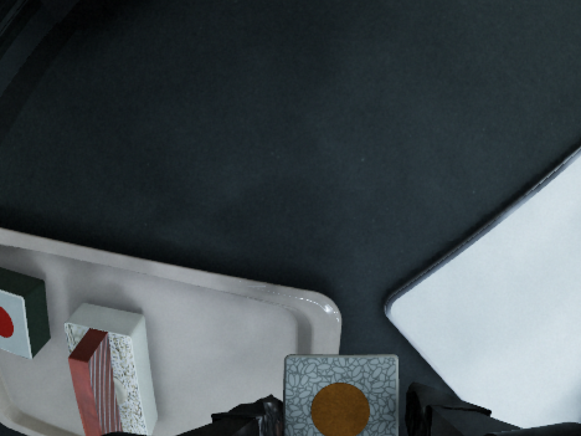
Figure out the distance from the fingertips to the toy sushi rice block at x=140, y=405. approximately 10.9 cm
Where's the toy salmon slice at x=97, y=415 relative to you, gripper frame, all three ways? left: 10.7 cm, then down: 1.9 cm, then forward: 0.8 cm
